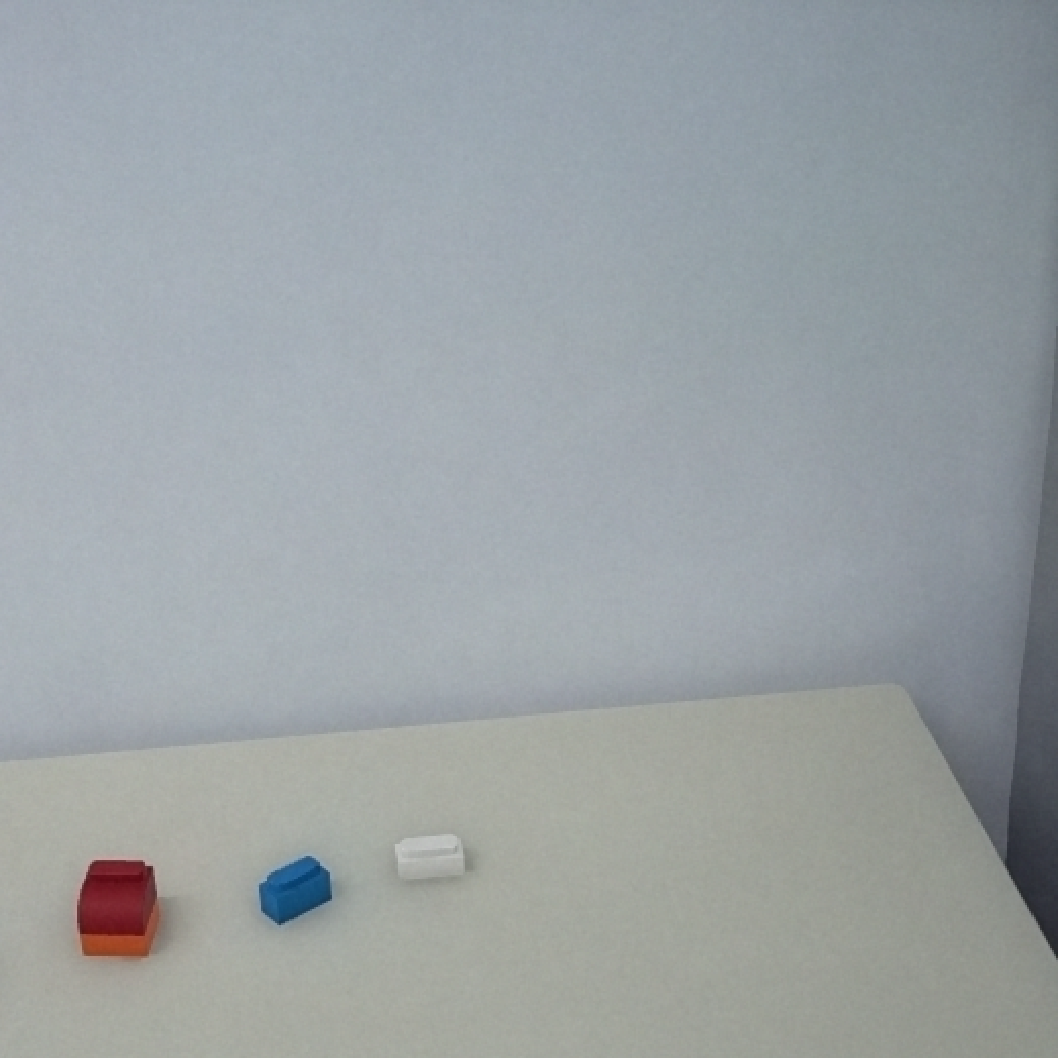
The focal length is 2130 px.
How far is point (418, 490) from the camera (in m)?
1.08
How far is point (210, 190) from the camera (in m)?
1.01
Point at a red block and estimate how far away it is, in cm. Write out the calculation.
Position in the image: (119, 906)
Edges: (119, 860), (119, 956)
Size in pixels = 956 - 860 = 96 px
True size ≈ 4.4 cm
Distance = focal length · true size / size in pixels = 2130 · 4.4 / 96 = 97.6 cm
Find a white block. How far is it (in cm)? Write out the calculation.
Position in the image: (443, 849)
Edges: (395, 859), (462, 853)
Size in pixels = √((462 - 395)² + (859 - 853)²) = 67 px
True size ≈ 3.2 cm
Distance = focal length · true size / size in pixels = 2130 · 3.2 / 67 = 101.7 cm
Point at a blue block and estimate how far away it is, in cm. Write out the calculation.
Position in the image: (282, 900)
Edges: (260, 907), (329, 872)
Size in pixels = √((329 - 260)² + (907 - 872)²) = 77 px
True size ≈ 3.6 cm
Distance = focal length · true size / size in pixels = 2130 · 3.6 / 77 = 99.6 cm
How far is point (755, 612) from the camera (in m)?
1.12
